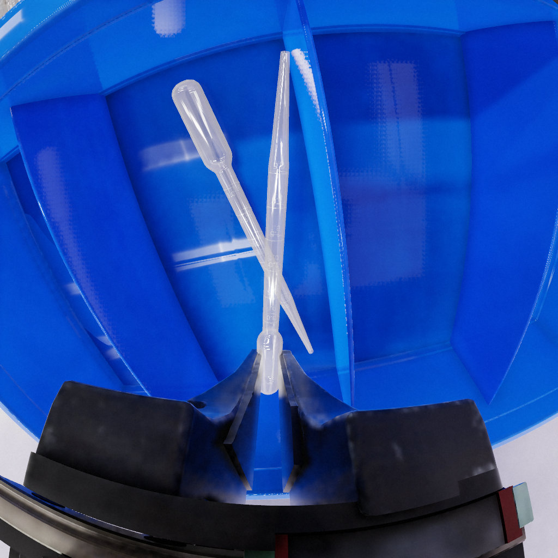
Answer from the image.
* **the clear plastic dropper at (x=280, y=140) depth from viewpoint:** 9 centimetres
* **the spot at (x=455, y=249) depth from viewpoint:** 14 centimetres
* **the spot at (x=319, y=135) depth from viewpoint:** 7 centimetres
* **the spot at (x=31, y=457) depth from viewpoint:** 2 centimetres
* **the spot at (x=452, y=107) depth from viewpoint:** 10 centimetres
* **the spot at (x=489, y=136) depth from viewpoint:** 9 centimetres
